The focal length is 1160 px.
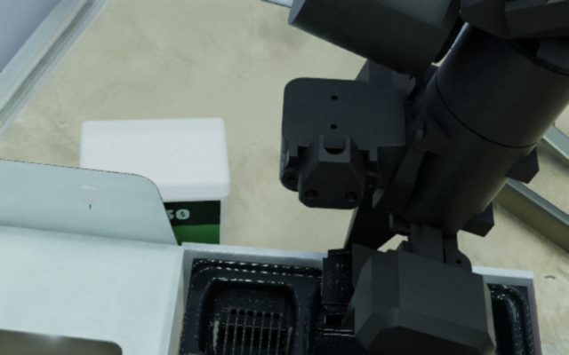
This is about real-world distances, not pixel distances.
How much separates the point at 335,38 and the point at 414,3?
38 millimetres

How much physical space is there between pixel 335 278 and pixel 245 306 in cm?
6.6

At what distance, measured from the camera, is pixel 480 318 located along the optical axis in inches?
20.45

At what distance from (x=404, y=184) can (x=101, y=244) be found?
216mm

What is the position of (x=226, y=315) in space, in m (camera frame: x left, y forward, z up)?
(0.033, 0.667, -0.079)

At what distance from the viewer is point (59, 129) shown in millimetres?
828

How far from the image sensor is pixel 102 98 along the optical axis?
0.854 meters

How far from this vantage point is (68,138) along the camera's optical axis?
822 millimetres

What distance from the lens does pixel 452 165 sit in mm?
527

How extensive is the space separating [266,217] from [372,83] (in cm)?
24.1

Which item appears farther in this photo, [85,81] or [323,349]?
[85,81]

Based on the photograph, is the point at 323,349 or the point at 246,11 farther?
the point at 246,11

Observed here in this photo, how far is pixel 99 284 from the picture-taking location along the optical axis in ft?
2.141

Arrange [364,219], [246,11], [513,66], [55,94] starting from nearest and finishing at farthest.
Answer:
[513,66], [364,219], [55,94], [246,11]

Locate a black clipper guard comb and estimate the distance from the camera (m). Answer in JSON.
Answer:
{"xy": [246, 305], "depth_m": 0.673}

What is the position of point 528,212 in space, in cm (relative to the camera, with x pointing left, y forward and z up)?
(-16.4, 78.0, -2.4)

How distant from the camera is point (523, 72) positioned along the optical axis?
0.486 m

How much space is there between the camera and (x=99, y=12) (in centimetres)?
92.5
